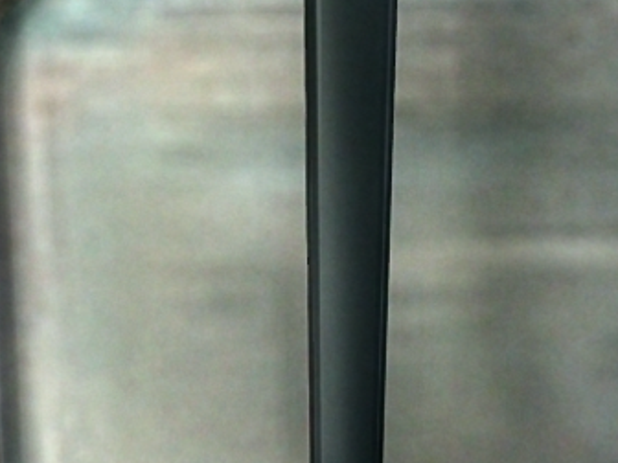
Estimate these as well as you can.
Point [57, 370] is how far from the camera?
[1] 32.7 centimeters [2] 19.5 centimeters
2
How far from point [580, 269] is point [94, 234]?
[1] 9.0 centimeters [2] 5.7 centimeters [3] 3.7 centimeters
2
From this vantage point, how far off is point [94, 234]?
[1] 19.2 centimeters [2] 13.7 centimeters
1
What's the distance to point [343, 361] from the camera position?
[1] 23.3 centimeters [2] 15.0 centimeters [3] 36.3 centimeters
2
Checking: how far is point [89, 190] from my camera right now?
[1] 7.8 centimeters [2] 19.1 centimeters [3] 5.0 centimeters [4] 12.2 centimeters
2
